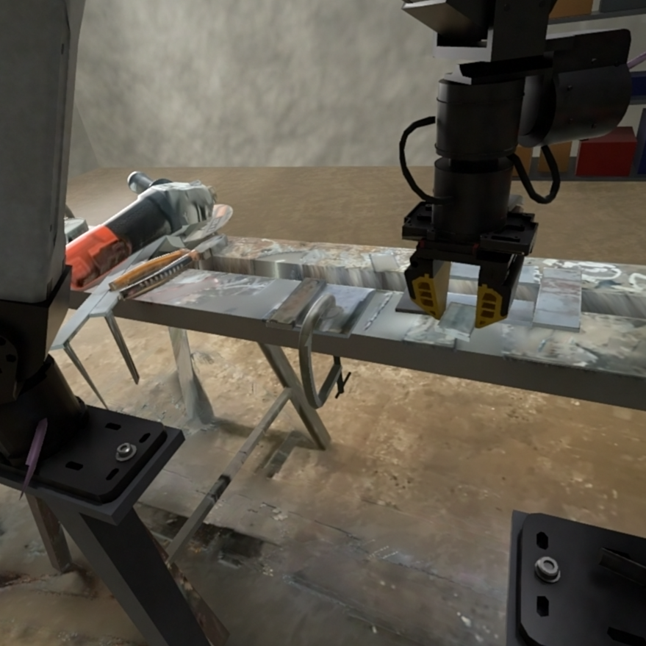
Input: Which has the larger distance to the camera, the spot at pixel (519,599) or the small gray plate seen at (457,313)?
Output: the small gray plate seen at (457,313)
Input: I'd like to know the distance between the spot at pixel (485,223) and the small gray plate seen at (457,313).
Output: 10.8 cm
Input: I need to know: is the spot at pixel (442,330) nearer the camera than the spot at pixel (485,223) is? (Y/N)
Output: N
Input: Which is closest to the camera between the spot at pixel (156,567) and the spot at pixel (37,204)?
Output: the spot at pixel (37,204)
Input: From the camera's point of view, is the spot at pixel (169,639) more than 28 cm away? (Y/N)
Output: Y
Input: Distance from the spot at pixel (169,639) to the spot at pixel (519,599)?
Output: 45.9 cm
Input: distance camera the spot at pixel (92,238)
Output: 64.2 cm
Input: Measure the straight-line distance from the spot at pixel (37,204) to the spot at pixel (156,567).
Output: 40.1 cm
